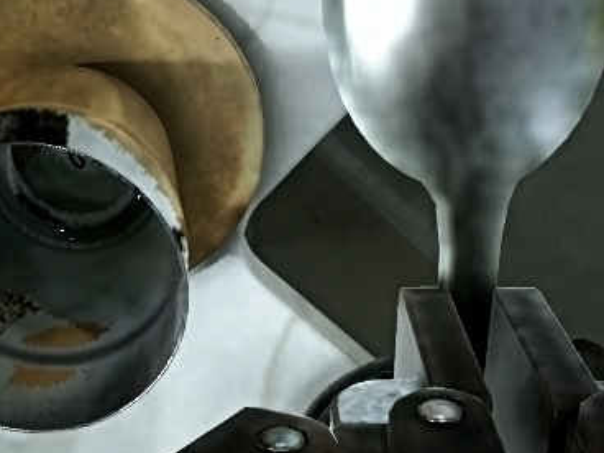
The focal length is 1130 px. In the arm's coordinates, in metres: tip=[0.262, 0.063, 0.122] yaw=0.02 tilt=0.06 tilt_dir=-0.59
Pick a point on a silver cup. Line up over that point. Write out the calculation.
Silver cup: at (9, 335)
Where the gripper would land: (340, 74)
Error right in the image ≈ -0.090 m
Error up in the image ≈ -0.051 m
Image right, in the arm's axes = (cos(yaw), sin(yaw)) = (cos(0.02), sin(0.02)) = (1.000, 0.020)
Image up, in the arm's axes = (-sin(yaw), cos(yaw)) = (-0.020, 1.000)
Move = error right × image right + error up × image up = -0.090 × (1.000, 0.020) + (-0.051) × (-0.020, 1.000) = (-0.089, -0.053) m
Target = tip + move = (0.262, 0.063) + (-0.089, -0.053) = (0.173, 0.010) m
Length of the move = √((-0.089)² + (-0.053)²) = 0.104 m
Lined up before moving (within 0.02 m)? 0.104 ≥ 0.02, so no
